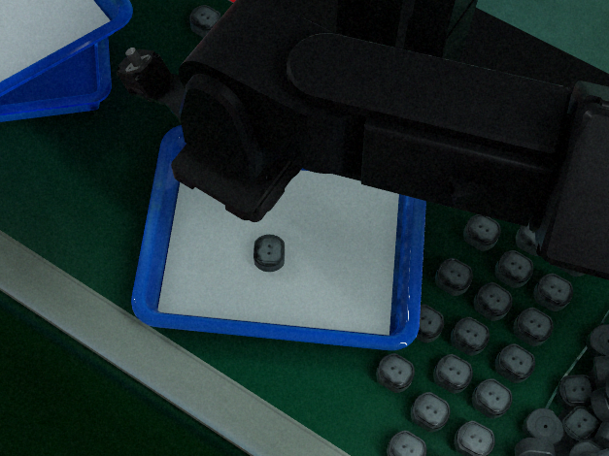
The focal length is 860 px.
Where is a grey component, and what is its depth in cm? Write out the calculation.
Position in the image: (273, 244)
Edge pixels: (269, 234), (269, 271)
Size in the image = 271 - 234 = 37 px
Actual size ~ 3.0 cm
Distance = focal length * actual size / size in the image = 860 * 3.0 / 37 = 69.7 cm
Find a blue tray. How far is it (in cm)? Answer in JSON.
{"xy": [153, 242], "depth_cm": 67.5}
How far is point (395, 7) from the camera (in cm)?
108.4
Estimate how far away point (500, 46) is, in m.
1.397
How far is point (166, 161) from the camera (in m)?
0.701
